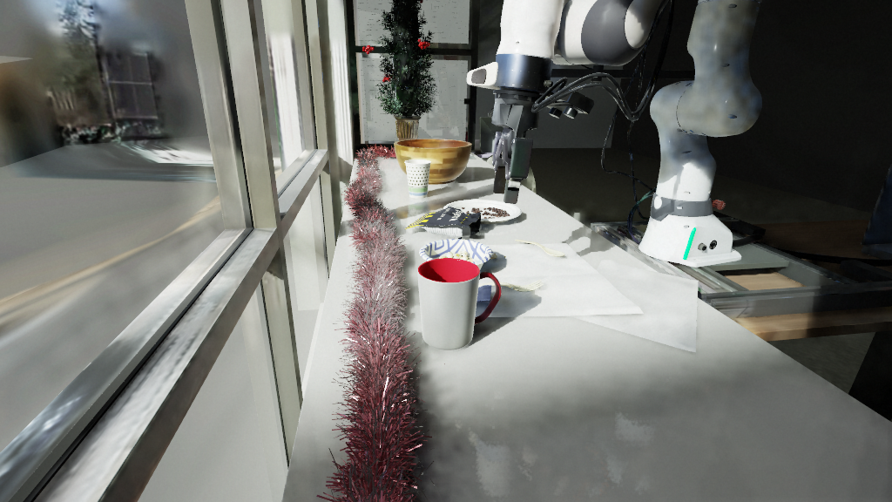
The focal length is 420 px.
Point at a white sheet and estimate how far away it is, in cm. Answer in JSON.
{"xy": [661, 292], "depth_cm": 77.0}
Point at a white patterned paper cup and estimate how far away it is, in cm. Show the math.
Pixel: (418, 177)
Edge pixels: (417, 159), (417, 198)
Size in pixels = 198 - 159 = 39 px
True size ≈ 13.7 cm
Depth = focal length · true size / size in pixels = 420 · 13.7 / 39 = 147.5 cm
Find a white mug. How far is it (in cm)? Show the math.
Pixel: (448, 314)
Edge pixels: (457, 259), (464, 346)
Size in pixels = √((464 - 457)² + (346 - 259)²) = 87 px
True size ≈ 12.6 cm
Depth = focal length · true size / size in pixels = 420 · 12.6 / 87 = 60.8 cm
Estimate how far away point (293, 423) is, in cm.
109.4
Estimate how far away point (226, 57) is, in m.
0.780
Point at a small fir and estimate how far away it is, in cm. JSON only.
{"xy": [411, 68], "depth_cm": 188.7}
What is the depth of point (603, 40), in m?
0.585
